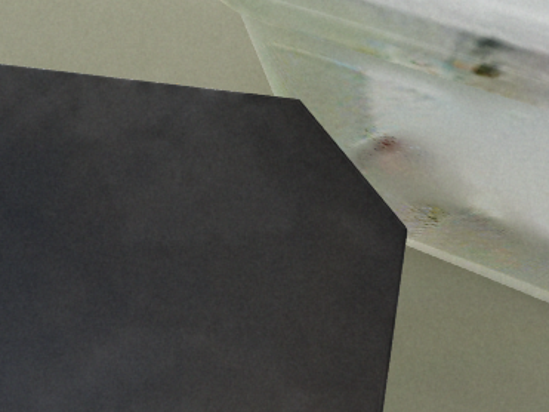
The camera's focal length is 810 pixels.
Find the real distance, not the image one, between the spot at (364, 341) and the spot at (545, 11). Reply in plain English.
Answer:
Around 16.2 cm.
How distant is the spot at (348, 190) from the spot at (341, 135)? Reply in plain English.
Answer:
It's about 12.2 cm.
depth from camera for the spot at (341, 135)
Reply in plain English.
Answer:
49.7 cm.
